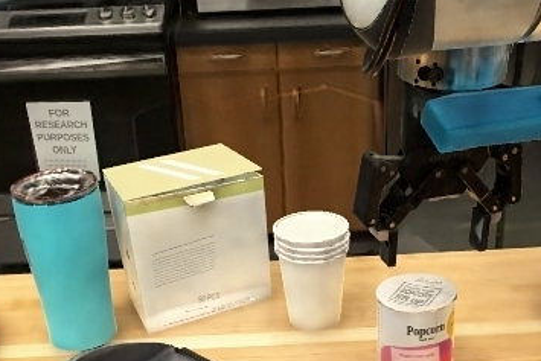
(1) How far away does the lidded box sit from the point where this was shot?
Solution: 93.6 cm
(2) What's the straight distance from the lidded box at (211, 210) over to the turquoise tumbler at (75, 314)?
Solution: 17.9 cm
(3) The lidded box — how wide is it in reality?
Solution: 16.5 cm
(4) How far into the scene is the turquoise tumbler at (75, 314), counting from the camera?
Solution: 92.1 cm
